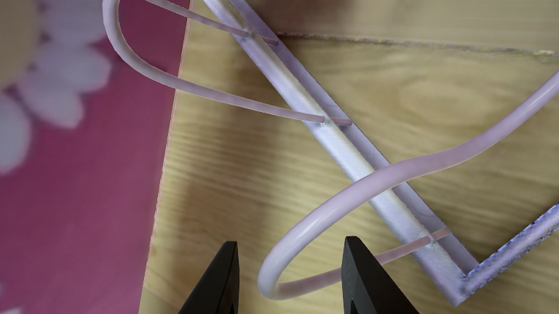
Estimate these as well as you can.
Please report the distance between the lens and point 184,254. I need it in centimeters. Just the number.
39.4
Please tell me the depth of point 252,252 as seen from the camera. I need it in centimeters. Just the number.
34.7
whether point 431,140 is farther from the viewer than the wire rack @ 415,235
yes
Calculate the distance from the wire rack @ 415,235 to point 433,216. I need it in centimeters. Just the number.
3.6
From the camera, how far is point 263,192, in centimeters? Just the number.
34.3
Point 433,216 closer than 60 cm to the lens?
yes
